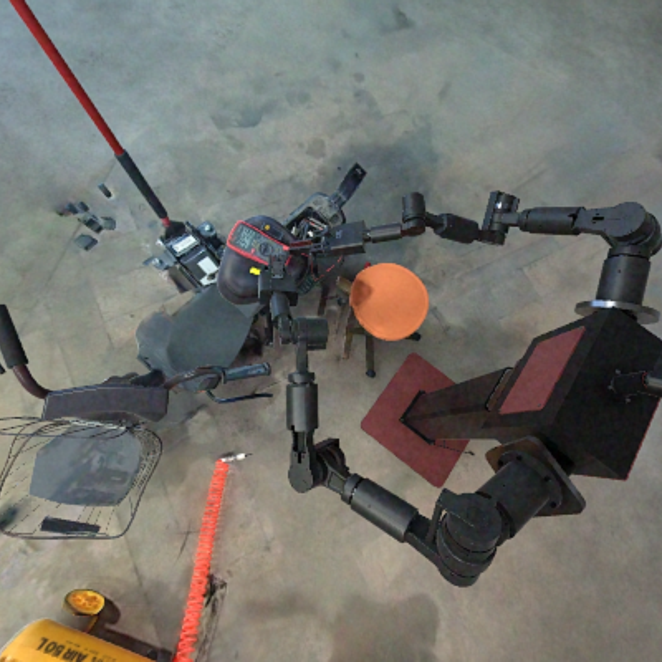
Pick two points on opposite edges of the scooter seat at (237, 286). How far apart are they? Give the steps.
Real span: about 15.0 cm
Endpoints: (236, 304), (240, 255)
Span in pixels = sqrt((240 - 236)^2 + (304 - 255)^2) = 49 px
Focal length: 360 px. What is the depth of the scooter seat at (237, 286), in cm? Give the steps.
Distance = focal length * real span / span in pixels = 360 * 15.0 / 49 = 110.2 cm
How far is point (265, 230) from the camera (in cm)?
110.0
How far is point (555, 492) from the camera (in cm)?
68.8
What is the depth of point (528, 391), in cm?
83.6
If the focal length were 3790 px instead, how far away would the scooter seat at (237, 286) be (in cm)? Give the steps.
Distance = focal length * real span / span in pixels = 3790 * 15.0 / 49 = 1160.2 cm
